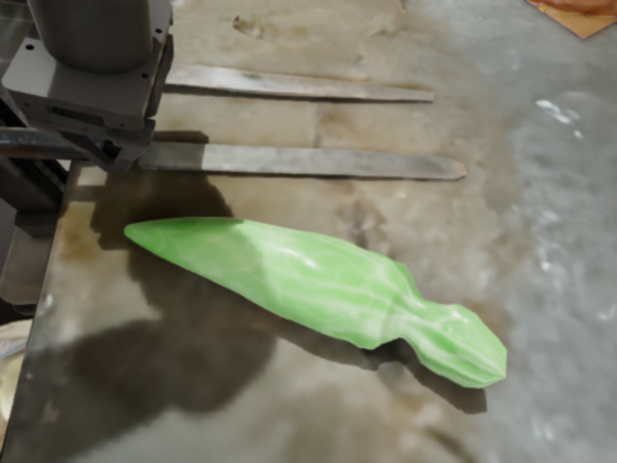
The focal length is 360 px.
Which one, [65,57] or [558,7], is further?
[558,7]

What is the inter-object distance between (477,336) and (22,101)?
26.9 cm

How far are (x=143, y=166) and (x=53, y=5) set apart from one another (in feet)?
0.431

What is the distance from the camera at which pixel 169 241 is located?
0.231m

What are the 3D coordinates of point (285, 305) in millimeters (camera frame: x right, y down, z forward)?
(-13, 43, 212)

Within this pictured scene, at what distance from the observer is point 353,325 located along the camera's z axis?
0.675ft

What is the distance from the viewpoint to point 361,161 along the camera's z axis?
1.000 ft

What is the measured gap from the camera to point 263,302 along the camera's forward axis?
22.1 centimetres

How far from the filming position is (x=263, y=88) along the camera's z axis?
0.335 metres

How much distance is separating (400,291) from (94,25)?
20.9 cm

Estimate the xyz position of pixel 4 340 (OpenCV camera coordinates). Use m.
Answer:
(-0.614, 0.221, 0.733)

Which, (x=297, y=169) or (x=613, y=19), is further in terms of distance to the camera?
(x=613, y=19)

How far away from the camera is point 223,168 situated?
293mm

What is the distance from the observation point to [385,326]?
21.1 centimetres

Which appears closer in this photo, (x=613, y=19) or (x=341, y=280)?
(x=341, y=280)

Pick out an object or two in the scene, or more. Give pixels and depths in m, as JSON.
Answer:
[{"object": "long metal utensil", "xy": [278, 88], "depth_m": 0.336}, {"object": "palette knife", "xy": [228, 154], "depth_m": 0.299}, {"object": "green icing bag", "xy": [241, 257], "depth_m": 0.213}]

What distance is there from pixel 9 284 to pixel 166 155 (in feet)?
2.950

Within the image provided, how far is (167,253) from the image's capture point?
23.3cm
